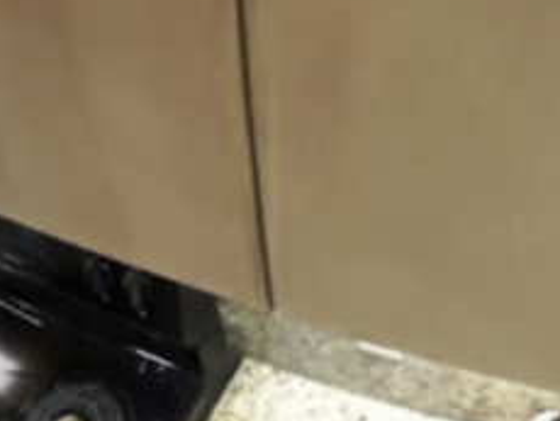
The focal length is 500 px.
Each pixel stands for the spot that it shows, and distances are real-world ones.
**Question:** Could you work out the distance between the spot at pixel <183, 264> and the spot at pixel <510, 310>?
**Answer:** Approximately 14.5 cm

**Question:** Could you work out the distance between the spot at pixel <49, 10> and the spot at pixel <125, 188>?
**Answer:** Approximately 8.4 cm

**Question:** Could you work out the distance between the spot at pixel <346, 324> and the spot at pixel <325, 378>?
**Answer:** Approximately 66.2 cm

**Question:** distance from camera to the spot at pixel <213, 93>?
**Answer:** Approximately 16.3 cm

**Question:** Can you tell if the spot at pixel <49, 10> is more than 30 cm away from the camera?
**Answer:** No

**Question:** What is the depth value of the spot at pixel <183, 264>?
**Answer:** Approximately 23.2 cm

